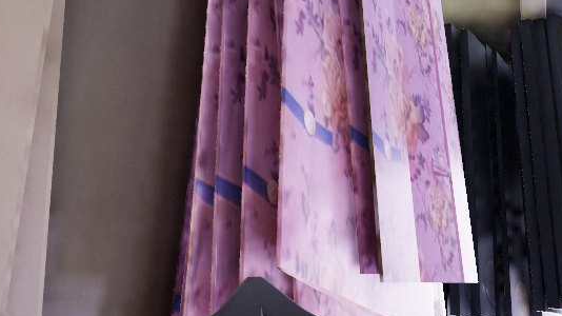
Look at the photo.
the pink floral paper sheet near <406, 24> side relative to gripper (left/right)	right
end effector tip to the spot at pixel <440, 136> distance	30.7 cm
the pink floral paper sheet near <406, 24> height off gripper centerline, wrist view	5.4 cm up
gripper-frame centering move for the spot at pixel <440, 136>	15.3 cm right, then 3.0 cm down
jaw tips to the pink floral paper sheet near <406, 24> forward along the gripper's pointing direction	28.1 cm
